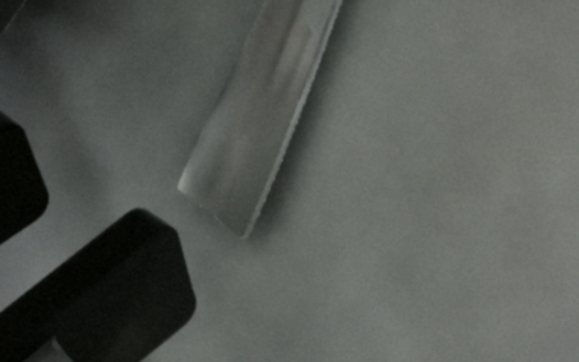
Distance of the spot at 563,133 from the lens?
about 32.0 cm

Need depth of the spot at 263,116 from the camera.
about 35.7 cm

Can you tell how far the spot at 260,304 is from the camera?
about 36.5 cm

